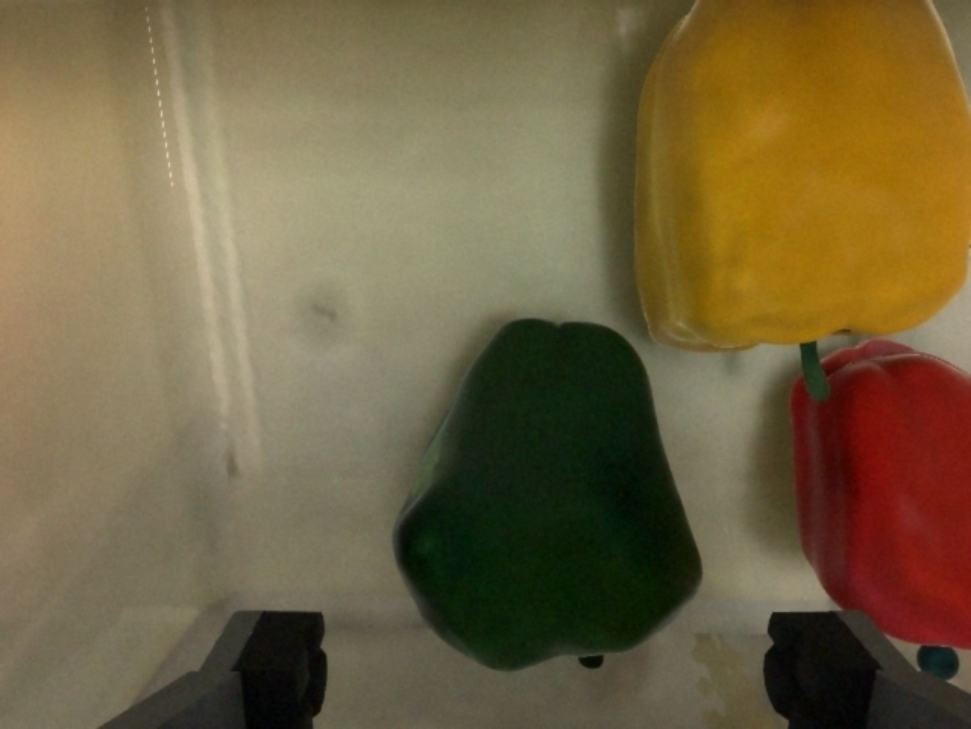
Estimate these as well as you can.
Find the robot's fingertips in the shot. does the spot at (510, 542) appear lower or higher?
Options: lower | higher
higher
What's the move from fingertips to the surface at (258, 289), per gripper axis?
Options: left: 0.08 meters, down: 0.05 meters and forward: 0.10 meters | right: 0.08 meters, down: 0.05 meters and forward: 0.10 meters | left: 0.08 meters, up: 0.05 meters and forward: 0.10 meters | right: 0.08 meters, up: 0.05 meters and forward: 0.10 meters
left: 0.08 meters, up: 0.05 meters and forward: 0.10 meters
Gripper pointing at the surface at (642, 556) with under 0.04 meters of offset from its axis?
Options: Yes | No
Yes
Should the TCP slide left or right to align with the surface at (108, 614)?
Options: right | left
left
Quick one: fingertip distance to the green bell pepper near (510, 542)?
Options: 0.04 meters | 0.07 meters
0.04 meters
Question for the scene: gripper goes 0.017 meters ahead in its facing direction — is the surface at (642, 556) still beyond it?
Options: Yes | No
Yes
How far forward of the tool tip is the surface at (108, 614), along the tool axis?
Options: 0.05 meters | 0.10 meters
0.05 meters
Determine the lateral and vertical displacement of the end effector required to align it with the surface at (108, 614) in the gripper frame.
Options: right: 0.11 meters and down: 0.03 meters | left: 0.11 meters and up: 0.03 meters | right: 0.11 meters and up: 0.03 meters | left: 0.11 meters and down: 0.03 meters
left: 0.11 meters and down: 0.03 meters
